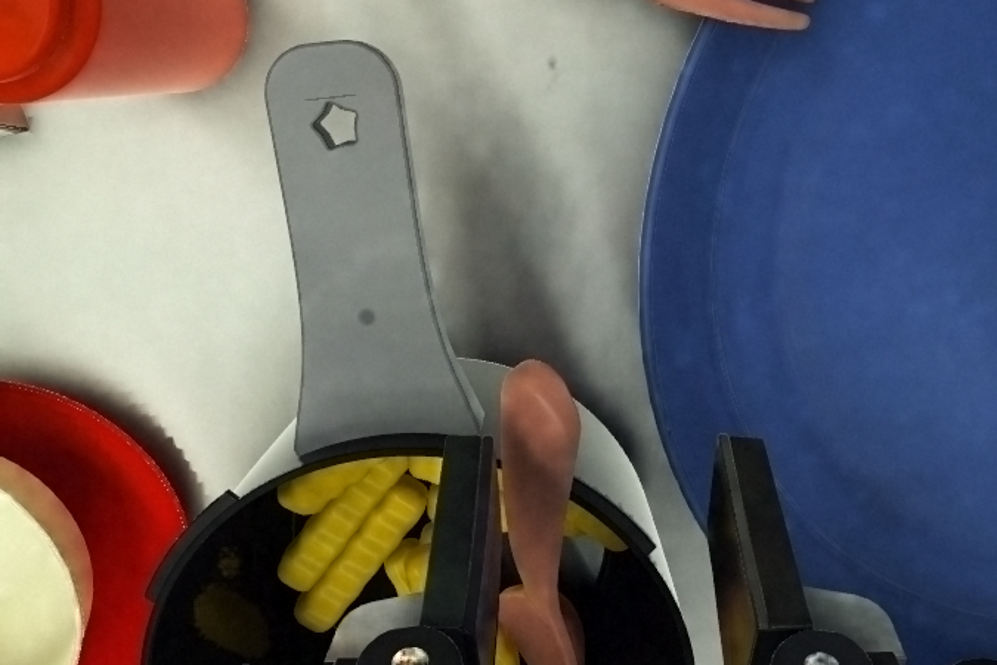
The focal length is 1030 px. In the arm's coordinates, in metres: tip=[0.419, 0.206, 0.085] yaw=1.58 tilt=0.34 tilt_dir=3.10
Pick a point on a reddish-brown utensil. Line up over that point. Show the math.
Reddish-brown utensil: pixel (533, 482)
Where the gripper would land: (578, 316)
Offset right in the image ≈ -0.011 m
Offset up in the image ≈ -0.002 m
Image right, in the arm's axes = (cos(yaw), sin(yaw)) = (cos(1.58), sin(1.58)) = (-0.009, 1.000)
Image up, in the arm's axes = (-sin(yaw), cos(yaw)) = (-1.000, -0.009)
Move = offset right × image right + offset up × image up = -0.011 × (-0.009, 1.000) + (-0.002) × (-1.000, -0.009) = (0.002, -0.011) m
Target = tip + move = (0.419, 0.206) + (0.002, -0.011) = (0.421, 0.195) m
Distance to move = √(0.002² + (-0.011)²) = 0.011 m
Lined up before the move (within 0.02 m)? 0.011 < 0.02, so yes
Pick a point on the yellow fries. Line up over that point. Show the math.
Yellow fries: pixel (399, 522)
Where the gripper would land: (578, 316)
Offset right in the image ≈ -0.047 m
Offset up in the image ≈ -0.052 m
Image right, in the arm's axes = (cos(yaw), sin(yaw)) = (cos(1.58), sin(1.58)) = (-0.009, 1.000)
Image up, in the arm's axes = (-sin(yaw), cos(yaw)) = (-1.000, -0.009)
Move = offset right × image right + offset up × image up = -0.047 × (-0.009, 1.000) + (-0.052) × (-1.000, -0.009) = (0.052, -0.047) m
Target = tip + move = (0.419, 0.206) + (0.052, -0.047) = (0.471, 0.159) m
Distance to move = √(0.052² + (-0.047)²) = 0.070 m
Lined up before the move (within 0.02 m)? 0.070 ≥ 0.02, so no
